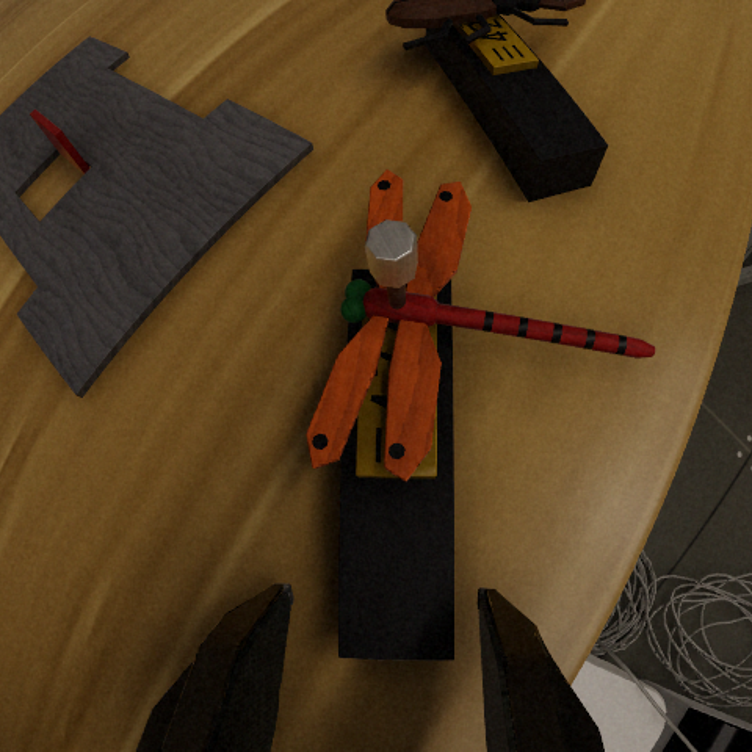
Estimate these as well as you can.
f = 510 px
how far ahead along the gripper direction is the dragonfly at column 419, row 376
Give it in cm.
2.4 cm.
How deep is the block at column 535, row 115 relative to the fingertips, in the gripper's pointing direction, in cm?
9.4 cm.
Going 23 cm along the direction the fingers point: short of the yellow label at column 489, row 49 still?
Nope.
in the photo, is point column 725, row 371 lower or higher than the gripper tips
Higher.
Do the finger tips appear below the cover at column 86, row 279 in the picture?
Yep.
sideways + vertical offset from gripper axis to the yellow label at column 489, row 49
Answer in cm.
Right by 3.1 cm, up by 13.1 cm.
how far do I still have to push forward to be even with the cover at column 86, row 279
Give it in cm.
7.4 cm.
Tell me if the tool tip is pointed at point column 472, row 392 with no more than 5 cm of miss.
Yep.
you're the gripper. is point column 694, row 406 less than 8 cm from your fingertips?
Nope.
